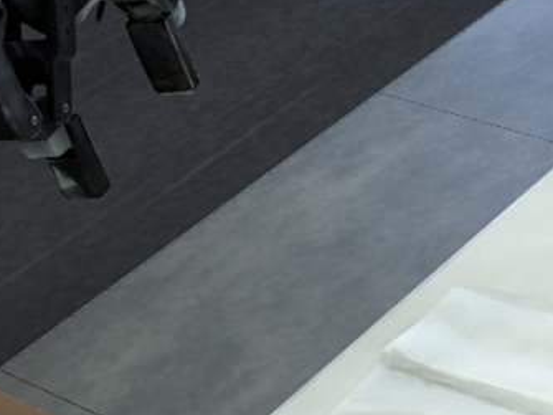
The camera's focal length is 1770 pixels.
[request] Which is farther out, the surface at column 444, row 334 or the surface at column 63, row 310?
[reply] surface at column 63, row 310
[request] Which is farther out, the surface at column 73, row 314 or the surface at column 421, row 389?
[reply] surface at column 73, row 314
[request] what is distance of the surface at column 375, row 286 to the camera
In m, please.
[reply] 2.61
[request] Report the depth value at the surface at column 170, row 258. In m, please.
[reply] 2.73
